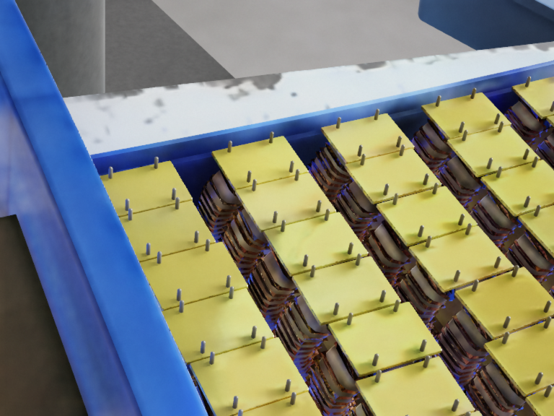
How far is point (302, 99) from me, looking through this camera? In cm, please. 41.1cm
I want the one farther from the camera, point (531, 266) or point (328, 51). point (328, 51)
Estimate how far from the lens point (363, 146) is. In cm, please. 33.4cm
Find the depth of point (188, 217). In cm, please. 30.2cm
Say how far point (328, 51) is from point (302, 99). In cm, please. 133.3cm
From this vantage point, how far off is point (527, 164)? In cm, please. 33.6cm
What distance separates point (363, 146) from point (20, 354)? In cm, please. 13.2cm
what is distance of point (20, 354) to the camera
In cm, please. 24.9cm
